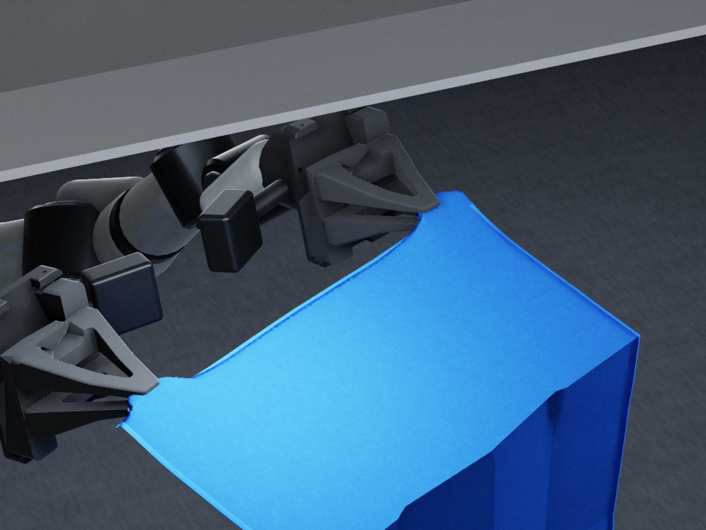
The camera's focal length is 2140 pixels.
The 3D distance between the spot at pixel (138, 400) and the spot at pixel (28, 295) comes to 0.10 meters.
From the lens, the spot at pixel (395, 352) is about 1.27 meters away.
The estimated distance from the spot at pixel (395, 352) to the spot at pixel (374, 477) is 0.10 meters.
The spot at pixel (138, 400) is at a depth of 1.19 meters.
The camera sees the spot at pixel (374, 477) at a depth of 1.19 meters.
The distance separating the spot at pixel (386, 366) and the spot at pixel (232, 427) is roughly 0.11 meters.
